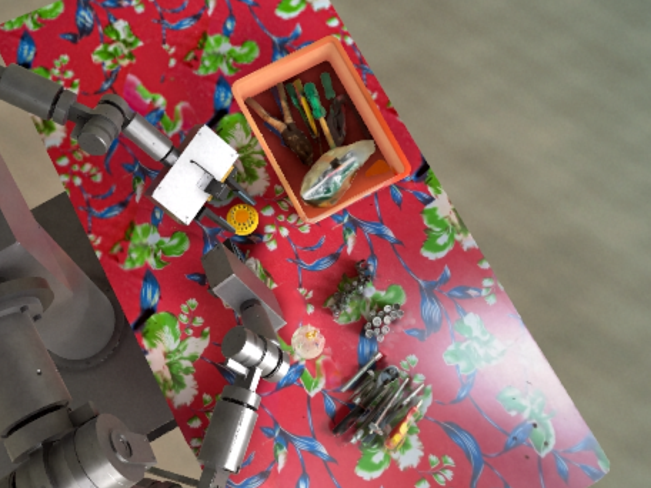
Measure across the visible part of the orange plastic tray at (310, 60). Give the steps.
Real size ≈ 28.0 cm
Edge pixels: (282, 58), (359, 199)
Apparent size = sqrt((359 - 282)^2 + (199 - 58)^2) = 161 px
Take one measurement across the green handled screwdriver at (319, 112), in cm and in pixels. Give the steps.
Real size ≈ 12.9 cm
Edge pixels: (307, 82), (333, 148)
Apparent size = sqrt((333 - 307)^2 + (148 - 82)^2) = 71 px
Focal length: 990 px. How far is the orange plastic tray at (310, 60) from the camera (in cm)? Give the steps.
Distance from the camera = focal length * real size / apparent size = 990 * 28.0 / 161 = 172.2 cm
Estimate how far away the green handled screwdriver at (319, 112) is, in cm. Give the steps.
Distance from the camera = focal length * real size / apparent size = 990 * 12.9 / 71 = 179.9 cm
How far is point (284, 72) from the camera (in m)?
1.752
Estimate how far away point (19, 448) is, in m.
1.071
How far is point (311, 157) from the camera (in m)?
1.726
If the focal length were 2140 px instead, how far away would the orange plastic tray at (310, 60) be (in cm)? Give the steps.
Distance from the camera = focal length * real size / apparent size = 2140 * 28.0 / 161 = 372.2 cm
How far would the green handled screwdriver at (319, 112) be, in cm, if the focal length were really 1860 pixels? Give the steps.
Distance from the camera = focal length * real size / apparent size = 1860 * 12.9 / 71 = 337.9 cm
